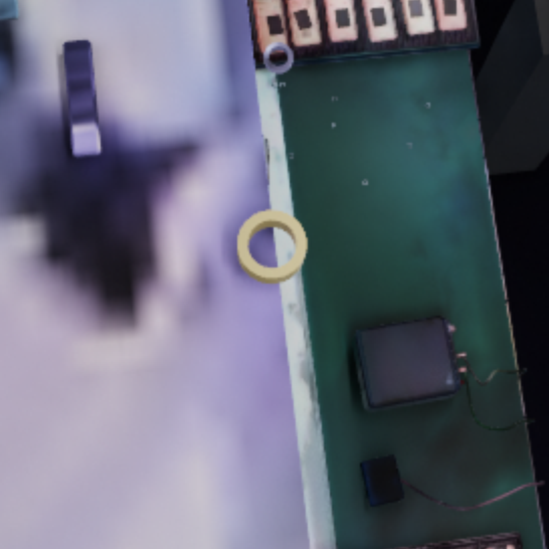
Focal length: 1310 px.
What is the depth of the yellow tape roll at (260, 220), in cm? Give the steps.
Actual size ≈ 8.0 cm
Opposite edges: (272, 209), (272, 283)
Apparent size = 283 − 209 = 74 px
Depth = focal length × actual size / apparent size = 1310 × 8.0 / 74 = 141.6 cm
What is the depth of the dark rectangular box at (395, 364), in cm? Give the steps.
Actual size ≈ 15.6 cm
Opposite edges: (358, 371), (464, 353)
Apparent size = √((464 − 358)² + (371 − 353)²) = 108 px
Depth = focal length × actual size / apparent size = 1310 × 15.6 / 108 = 189.2 cm
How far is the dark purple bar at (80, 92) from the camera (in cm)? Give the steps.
Actual size ≈ 13.4 cm
Opposite edges: (76, 40), (87, 156)
Apparent size = √((87 − 76)² + (156 − 40)²) = 117 px
Depth = focal length × actual size / apparent size = 1310 × 13.4 / 117 = 150.0 cm
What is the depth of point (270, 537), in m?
1.376
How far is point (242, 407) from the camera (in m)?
1.402
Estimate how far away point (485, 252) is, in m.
1.932
